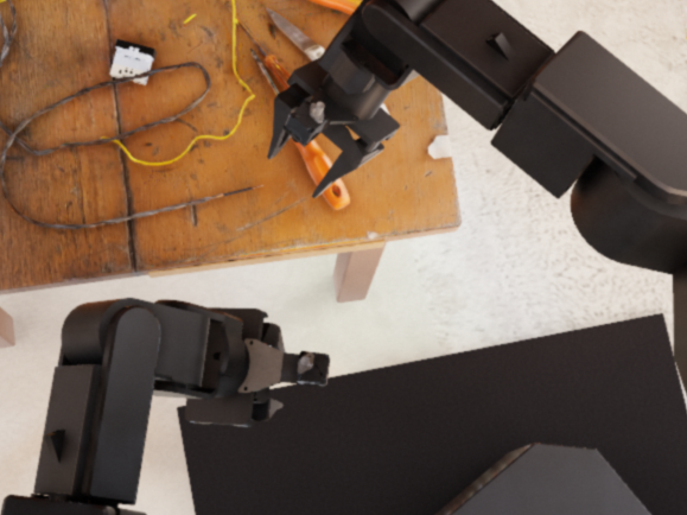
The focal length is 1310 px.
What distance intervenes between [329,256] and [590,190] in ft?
3.426

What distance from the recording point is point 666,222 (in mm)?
1041

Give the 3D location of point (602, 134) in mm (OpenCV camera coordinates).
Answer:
(204, -97, 1028)

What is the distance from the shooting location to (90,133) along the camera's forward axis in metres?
1.381

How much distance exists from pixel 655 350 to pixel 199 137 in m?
1.005

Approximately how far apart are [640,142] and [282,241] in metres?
0.454

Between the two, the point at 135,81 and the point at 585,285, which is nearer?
the point at 135,81

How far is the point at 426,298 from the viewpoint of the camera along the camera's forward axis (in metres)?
2.094

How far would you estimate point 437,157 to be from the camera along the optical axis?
1.393 meters

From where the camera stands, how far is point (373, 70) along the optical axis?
3.850 feet

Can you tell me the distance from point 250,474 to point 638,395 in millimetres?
624

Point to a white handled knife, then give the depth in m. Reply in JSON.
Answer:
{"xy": [304, 42], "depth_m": 1.409}

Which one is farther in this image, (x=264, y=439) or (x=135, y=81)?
(x=264, y=439)

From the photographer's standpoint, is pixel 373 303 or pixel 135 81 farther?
pixel 373 303

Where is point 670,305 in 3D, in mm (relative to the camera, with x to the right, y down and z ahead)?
(533, 78, 2118)

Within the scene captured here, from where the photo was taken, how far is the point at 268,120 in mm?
1394

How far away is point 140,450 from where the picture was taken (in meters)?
1.003

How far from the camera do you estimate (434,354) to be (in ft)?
6.808
